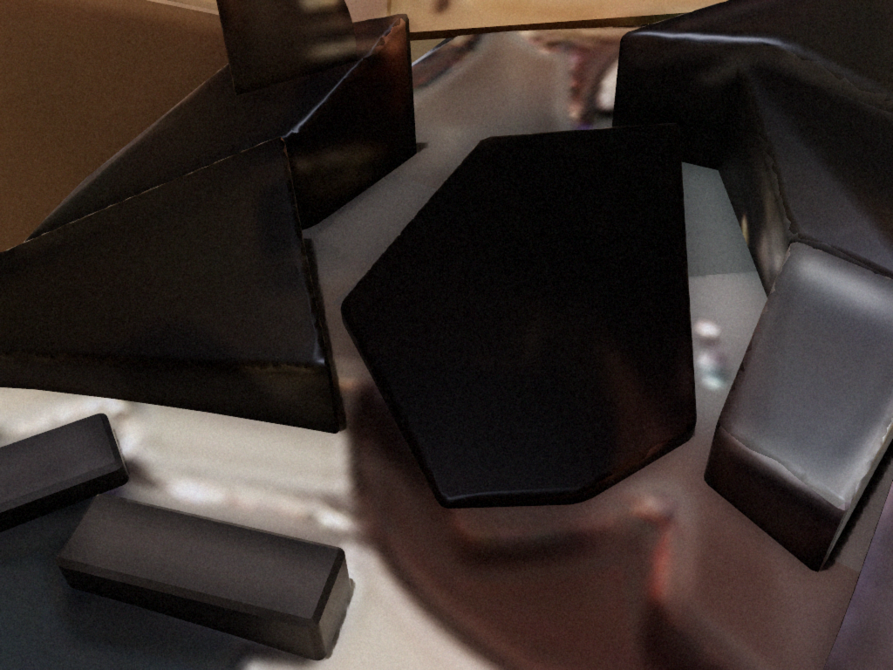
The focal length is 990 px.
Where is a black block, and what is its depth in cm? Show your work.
Position in the image: (276, 608)
Endpoints: (74, 528), (343, 609)
Size in the image = sqrt((343 - 74)^2 + (609 - 528)^2) = 281 px
Real size ≈ 4.4 cm
Depth = focal length * real size / size in the image = 990 * 4.4 / 281 = 15.5 cm
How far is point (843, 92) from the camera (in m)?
0.20
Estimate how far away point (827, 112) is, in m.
0.20
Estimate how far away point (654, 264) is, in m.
0.20
